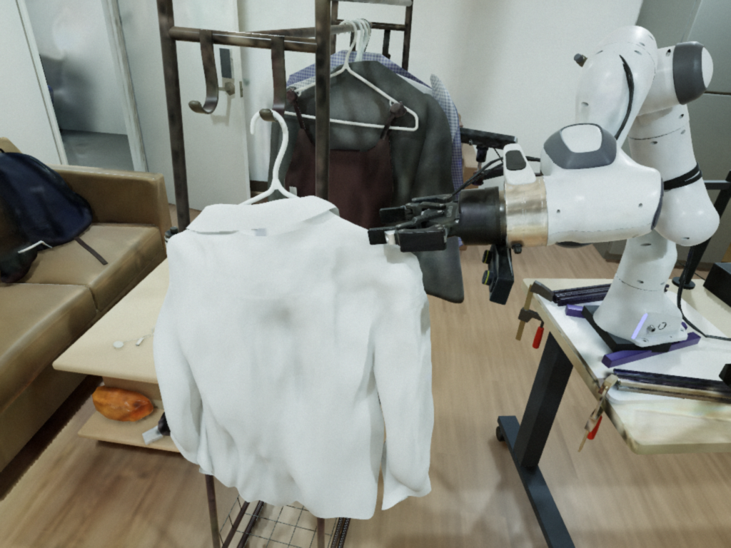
The range from the camera to the clothes rack at pixel <300, 38> is 57.6 centimetres.
Of the white shirt at pixel <228, 347> and the backpack at pixel <46, 212>, the one nearer the lens is the white shirt.
Judging by eye, the maroon garment at pixel <368, 177> is 122.5 centimetres from the camera.
The camera is separated from the spot at <377, 506> by 159.5 centimetres.
The range from the camera to the spot at <647, 154> is 96.7 centimetres.
